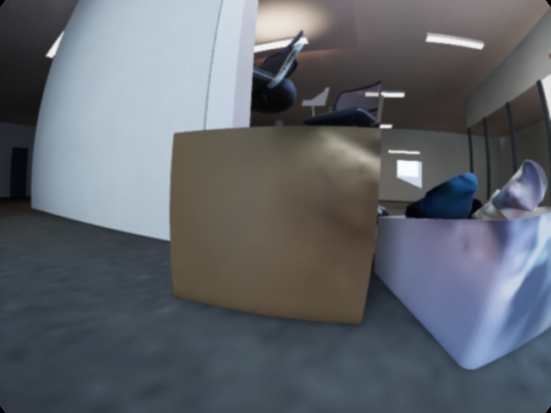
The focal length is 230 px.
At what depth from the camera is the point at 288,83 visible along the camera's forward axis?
1044mm

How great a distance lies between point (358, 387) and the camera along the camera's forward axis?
0.165 m

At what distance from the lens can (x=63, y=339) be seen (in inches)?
6.62

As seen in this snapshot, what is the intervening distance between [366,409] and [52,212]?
7.384 ft

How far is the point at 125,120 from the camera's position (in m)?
0.864

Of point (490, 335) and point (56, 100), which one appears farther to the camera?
point (56, 100)

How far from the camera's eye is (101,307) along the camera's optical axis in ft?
0.880

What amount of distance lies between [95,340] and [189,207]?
23.2 centimetres

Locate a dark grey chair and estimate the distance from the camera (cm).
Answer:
(265, 77), 97.5 cm

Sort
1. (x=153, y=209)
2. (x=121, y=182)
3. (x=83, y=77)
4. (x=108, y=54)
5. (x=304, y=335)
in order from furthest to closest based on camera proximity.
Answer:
(x=83, y=77) → (x=108, y=54) → (x=121, y=182) → (x=153, y=209) → (x=304, y=335)

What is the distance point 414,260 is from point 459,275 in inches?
4.47

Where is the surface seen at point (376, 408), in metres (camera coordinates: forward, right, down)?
(0.134, 0.086, 0.172)

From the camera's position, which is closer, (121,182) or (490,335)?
(490,335)

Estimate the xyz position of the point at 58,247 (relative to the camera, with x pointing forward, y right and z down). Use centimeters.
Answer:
(51.9, -69.7, 13.2)

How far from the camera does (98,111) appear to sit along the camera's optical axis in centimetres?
96.6

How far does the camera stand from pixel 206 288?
33.9 cm

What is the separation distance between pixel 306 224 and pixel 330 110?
1.871 m

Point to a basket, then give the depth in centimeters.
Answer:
[492,273], 14.3 centimeters

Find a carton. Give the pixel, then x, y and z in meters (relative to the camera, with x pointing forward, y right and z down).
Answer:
(269,238), at (0.306, -0.007, 0.042)

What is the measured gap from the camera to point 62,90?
4.152 ft
